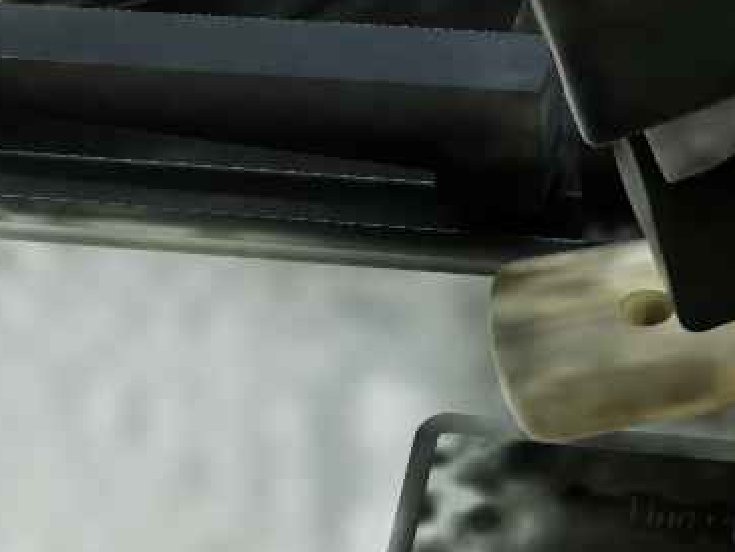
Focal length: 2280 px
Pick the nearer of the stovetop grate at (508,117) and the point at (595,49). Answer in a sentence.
The point at (595,49) is in front.
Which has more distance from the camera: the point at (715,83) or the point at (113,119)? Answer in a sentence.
The point at (113,119) is farther.
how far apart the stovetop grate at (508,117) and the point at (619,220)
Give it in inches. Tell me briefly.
About 0.8 inches, straight-line.
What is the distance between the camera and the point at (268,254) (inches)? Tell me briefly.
12.0 inches or so.
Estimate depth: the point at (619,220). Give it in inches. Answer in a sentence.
It's about 12.1 inches away.
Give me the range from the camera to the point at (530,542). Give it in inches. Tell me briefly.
Depth: 10.7 inches.
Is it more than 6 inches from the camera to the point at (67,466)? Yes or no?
Yes
